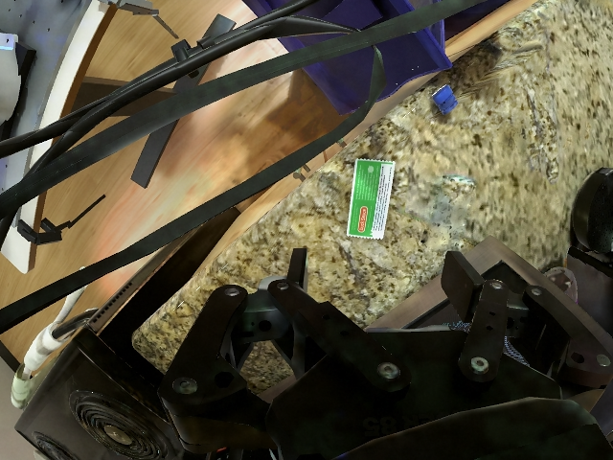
**Tell me the end-effector-frame translation to the small blue cap at (441,98).
a: 9.3 centimetres left, 10.0 centimetres up and 16.8 centimetres forward
b: 9.3 centimetres right, 10.0 centimetres up and 16.8 centimetres forward
c: 9.3 centimetres right, 10.0 centimetres down and 16.8 centimetres forward
d: 9.3 centimetres left, 10.0 centimetres down and 16.8 centimetres forward**
b

**Tell me the end-effector-frame translation to the point at (406,3).
a: 1.7 centimetres right, 14.3 centimetres down and 2.0 centimetres forward
b: 1.7 centimetres right, 14.3 centimetres up and 2.0 centimetres forward**
b

**Tell me the end-effector-frame translation to the point at (518,187).
a: 22.0 centimetres right, 0.7 centimetres up and 19.1 centimetres forward
b: 22.0 centimetres left, 0.7 centimetres up and 19.1 centimetres forward**
a

